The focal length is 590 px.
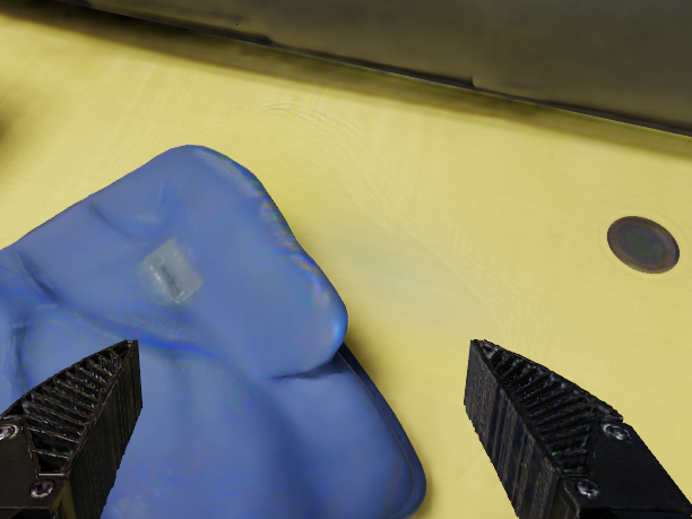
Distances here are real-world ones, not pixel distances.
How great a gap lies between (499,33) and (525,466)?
39.6cm

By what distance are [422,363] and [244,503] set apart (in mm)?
174

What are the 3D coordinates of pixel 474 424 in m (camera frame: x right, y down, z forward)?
(0.040, 0.052, 0.190)

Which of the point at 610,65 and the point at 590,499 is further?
the point at 610,65

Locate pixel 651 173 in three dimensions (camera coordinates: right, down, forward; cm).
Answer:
(27.1, -7.7, 56.0)

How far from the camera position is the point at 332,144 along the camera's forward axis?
543 mm

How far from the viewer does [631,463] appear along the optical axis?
0.14 meters

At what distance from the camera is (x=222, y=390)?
1.131 ft

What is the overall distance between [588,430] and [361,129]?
439 millimetres

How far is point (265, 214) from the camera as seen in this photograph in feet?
1.25

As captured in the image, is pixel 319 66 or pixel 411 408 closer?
pixel 411 408

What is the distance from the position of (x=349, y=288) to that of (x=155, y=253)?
0.503ft

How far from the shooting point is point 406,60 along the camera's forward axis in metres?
0.54

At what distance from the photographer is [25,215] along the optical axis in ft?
1.53

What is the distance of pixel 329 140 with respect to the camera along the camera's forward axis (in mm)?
545

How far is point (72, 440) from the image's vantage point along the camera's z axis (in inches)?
5.28

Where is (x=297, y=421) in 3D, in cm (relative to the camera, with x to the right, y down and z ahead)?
(-2.9, 9.7, 34.7)

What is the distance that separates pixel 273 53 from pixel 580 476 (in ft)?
1.81

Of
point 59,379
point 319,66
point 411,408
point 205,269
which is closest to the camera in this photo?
point 59,379

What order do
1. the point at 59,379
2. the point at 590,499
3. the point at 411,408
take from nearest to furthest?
the point at 590,499
the point at 59,379
the point at 411,408

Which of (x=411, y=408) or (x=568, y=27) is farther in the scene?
(x=568, y=27)

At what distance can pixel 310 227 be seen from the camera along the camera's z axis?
0.49 meters

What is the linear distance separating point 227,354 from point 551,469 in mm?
252
